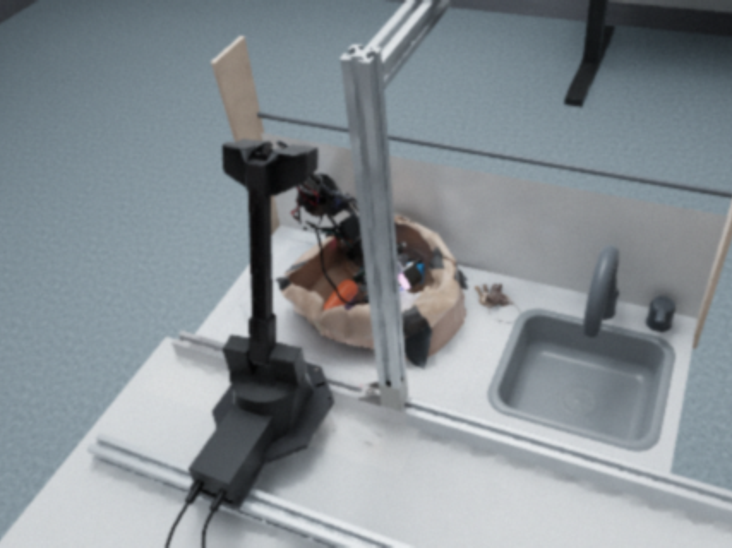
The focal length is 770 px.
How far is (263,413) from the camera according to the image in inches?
39.13

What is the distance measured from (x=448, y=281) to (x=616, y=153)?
1815mm

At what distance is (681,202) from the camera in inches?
98.57

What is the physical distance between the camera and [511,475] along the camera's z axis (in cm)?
100.5

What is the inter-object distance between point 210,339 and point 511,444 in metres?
0.48

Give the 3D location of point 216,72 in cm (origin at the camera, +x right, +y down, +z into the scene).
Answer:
(-21.8, -29.4, 112.4)

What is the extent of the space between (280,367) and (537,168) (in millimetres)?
1933

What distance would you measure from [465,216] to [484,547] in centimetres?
50.5

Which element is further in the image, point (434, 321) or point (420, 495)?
point (434, 321)

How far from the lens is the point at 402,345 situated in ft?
3.26

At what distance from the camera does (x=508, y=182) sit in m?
1.13

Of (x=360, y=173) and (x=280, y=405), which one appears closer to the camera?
(x=360, y=173)

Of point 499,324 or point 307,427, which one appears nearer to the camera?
point 307,427

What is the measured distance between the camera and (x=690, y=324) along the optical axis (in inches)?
45.18

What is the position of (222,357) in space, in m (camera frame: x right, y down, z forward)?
(-0.217, 0.126, 1.161)

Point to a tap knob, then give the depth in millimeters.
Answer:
(664,309), 1113 millimeters

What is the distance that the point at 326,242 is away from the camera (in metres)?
1.23

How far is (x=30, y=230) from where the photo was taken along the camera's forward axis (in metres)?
2.70
